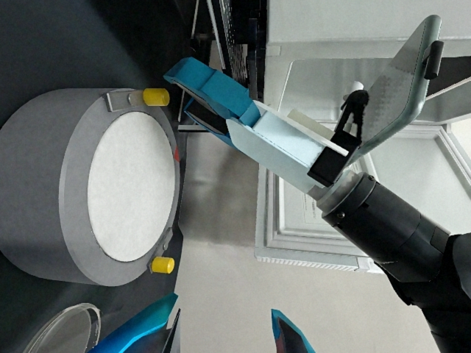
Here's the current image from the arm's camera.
Prompt: Tell me the along-axis distance from the gripper's tips to the disc seen at (121,212). I need it in cm. A rough figure will do. Write numbers in words.
Response: twelve centimetres

Prompt: What lateral offset do the fingertips have to make up to be aligned with the disc seen at (121,212)? I need it in cm. A rough figure will do. Write numbers in words.
Response: left: eleven centimetres

Prompt: How far should I advance the hand so its fingertips are level with pixel (327,265)? I need it in cm. A rough figure will do. Write numbers in words.
Response: twenty-one centimetres

Prompt: Robot, how far are your fingertips from pixel (411,287)? I need it in cm. A rough figure will do. Write numbers in words.
Response: eighteen centimetres

Prompt: displacement to pixel (9,207), fingertip origin, gripper axes
I need it in cm. A rough figure will do. Write numbers in words.
Response: left: sixteen centimetres, then up: two centimetres, then forward: seven centimetres

